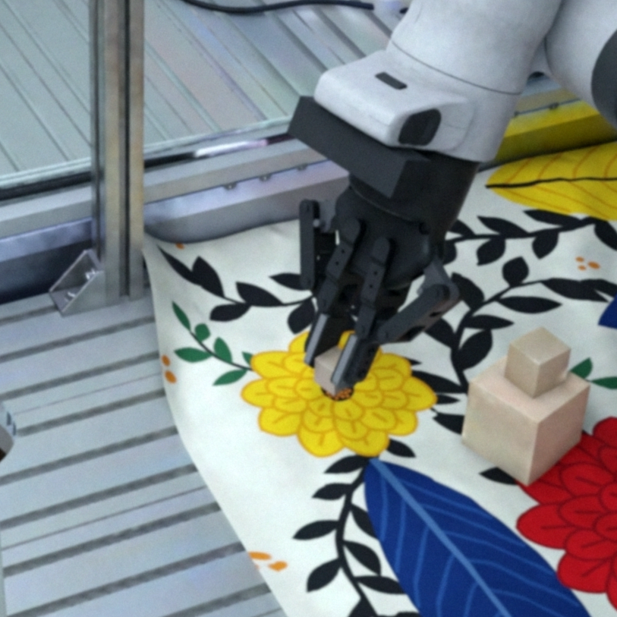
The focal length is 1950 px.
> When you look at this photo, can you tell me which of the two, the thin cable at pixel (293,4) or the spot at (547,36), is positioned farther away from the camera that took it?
The thin cable at pixel (293,4)
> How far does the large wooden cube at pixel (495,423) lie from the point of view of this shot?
1.31 m
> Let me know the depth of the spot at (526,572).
1.25 m
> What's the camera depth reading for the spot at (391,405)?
1.37 m
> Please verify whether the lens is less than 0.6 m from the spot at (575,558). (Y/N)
N
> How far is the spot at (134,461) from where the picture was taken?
1.32 m
